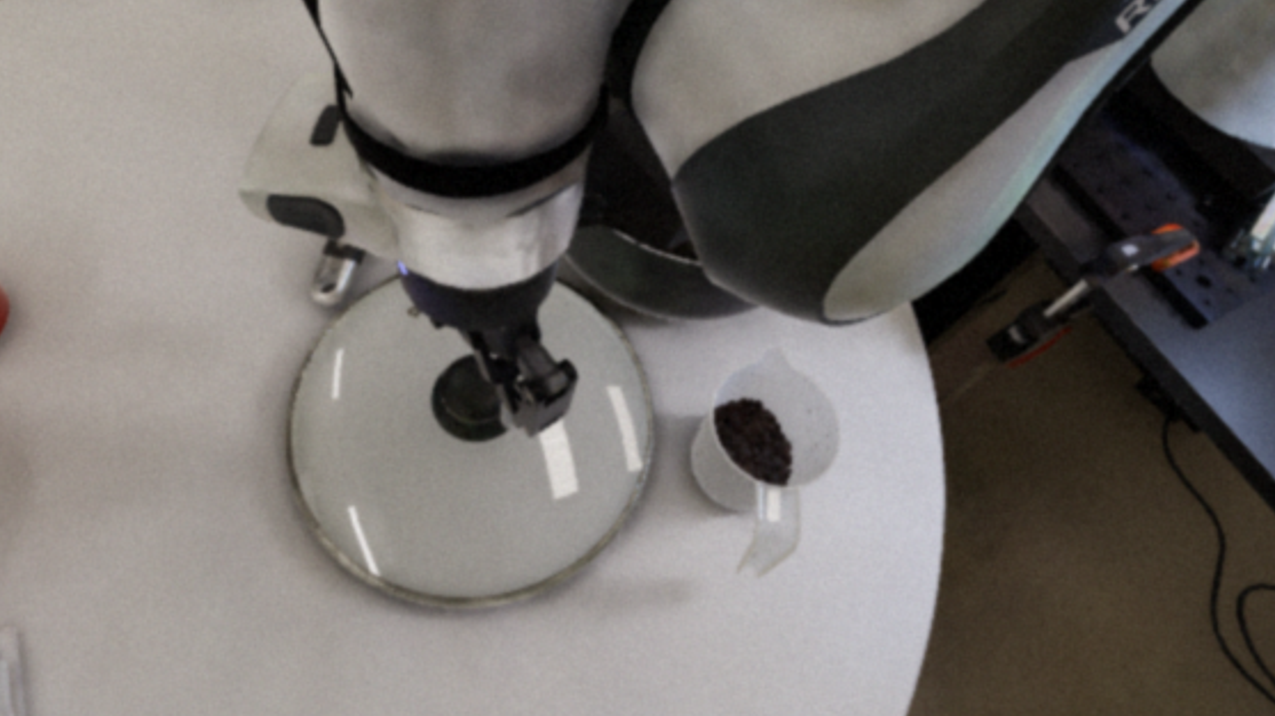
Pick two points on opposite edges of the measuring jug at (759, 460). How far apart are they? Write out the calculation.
Real span ≈ 7.9 cm
Endpoints: (698, 433), (813, 484)
Span in pixels = √((813 - 698)² + (484 - 433)²) = 126 px
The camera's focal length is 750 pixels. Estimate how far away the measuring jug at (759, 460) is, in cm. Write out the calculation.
Depth = focal length × real span / span in pixels = 750 × 7.9 / 126 = 47.0 cm
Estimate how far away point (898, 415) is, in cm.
56.9
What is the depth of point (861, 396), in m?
0.57
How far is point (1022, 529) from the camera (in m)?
1.31
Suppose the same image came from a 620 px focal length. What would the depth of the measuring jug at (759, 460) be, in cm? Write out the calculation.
Depth = focal length × real span / span in pixels = 620 × 7.9 / 126 = 38.9 cm
